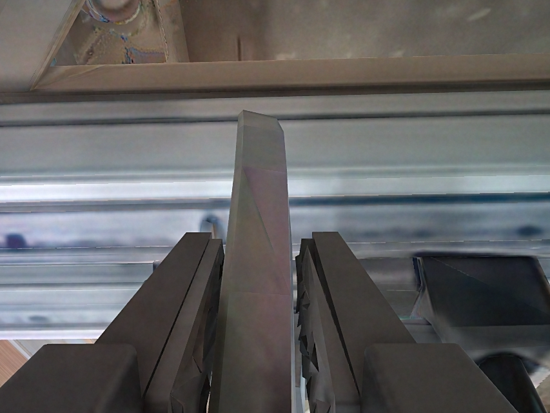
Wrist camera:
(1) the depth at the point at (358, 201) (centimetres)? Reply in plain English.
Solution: Looking through the camera, the point at (358, 201) is about 15.7cm away.
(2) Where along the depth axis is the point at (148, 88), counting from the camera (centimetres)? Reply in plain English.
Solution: The range from the camera to the point at (148, 88) is 22.7cm.
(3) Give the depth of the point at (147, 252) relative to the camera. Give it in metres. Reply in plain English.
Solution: The range from the camera to the point at (147, 252) is 0.161m.
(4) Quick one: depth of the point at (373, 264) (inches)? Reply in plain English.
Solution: The camera is separated from the point at (373, 264) by 6.3in.
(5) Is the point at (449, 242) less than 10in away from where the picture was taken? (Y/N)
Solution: Y.
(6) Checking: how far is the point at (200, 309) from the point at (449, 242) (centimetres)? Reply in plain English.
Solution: Straight-line distance, the point at (200, 309) to the point at (449, 242): 13.7cm.
